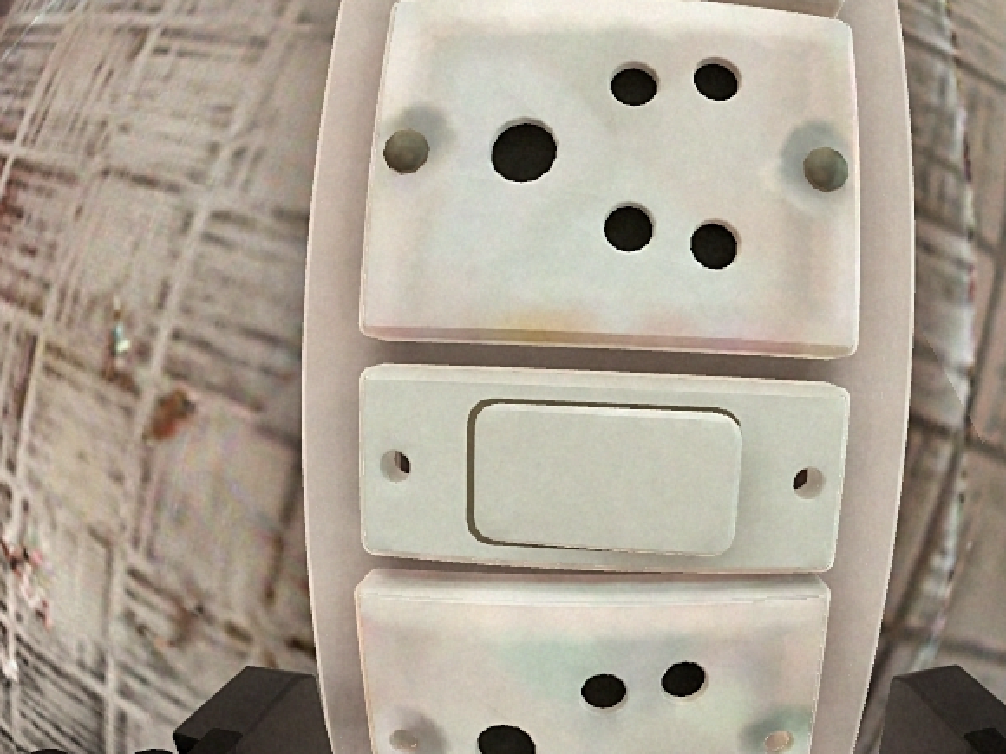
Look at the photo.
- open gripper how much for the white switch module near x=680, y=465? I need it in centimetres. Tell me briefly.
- Close to 2.2 centimeters.
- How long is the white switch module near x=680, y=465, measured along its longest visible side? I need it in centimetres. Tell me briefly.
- About 5.6 centimeters.
